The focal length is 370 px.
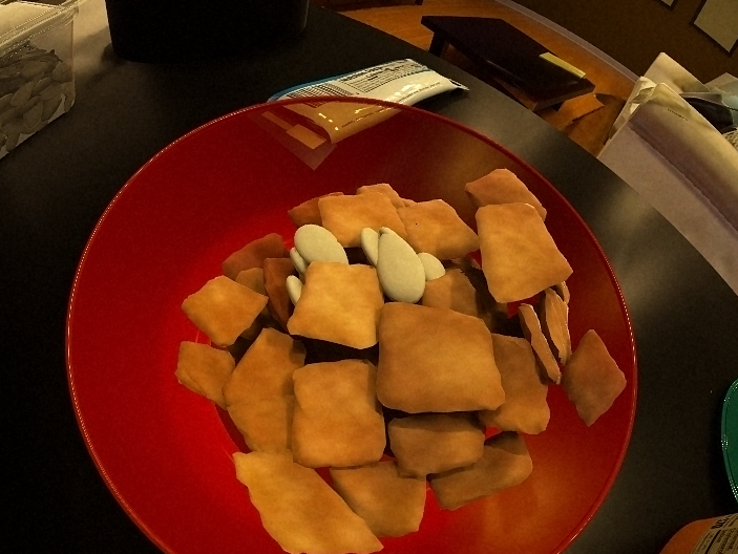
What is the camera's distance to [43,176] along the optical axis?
12.1cm

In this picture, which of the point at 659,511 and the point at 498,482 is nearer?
the point at 498,482

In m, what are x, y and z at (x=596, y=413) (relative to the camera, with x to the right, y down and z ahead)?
(0.043, 0.026, 0.058)

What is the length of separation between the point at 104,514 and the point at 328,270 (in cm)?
9.1

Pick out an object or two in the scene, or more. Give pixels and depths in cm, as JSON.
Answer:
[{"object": "coffee table", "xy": [524, 66], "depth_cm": 157.1}]

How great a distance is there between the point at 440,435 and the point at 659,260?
18.5 centimetres

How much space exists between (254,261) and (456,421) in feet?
0.227

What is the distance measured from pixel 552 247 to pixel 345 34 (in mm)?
247

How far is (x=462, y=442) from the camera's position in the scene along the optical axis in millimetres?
66

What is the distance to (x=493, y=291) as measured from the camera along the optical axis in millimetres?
73

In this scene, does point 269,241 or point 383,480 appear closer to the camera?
point 383,480

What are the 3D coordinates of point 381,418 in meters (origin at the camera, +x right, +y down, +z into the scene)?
(0.002, 0.028, 0.070)

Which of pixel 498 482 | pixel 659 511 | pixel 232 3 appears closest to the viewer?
pixel 498 482

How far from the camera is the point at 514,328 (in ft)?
0.259

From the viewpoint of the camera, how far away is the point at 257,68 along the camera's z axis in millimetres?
190

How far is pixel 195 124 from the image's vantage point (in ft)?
0.502

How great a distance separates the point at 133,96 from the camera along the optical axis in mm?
161

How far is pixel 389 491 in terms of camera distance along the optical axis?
6.3 cm
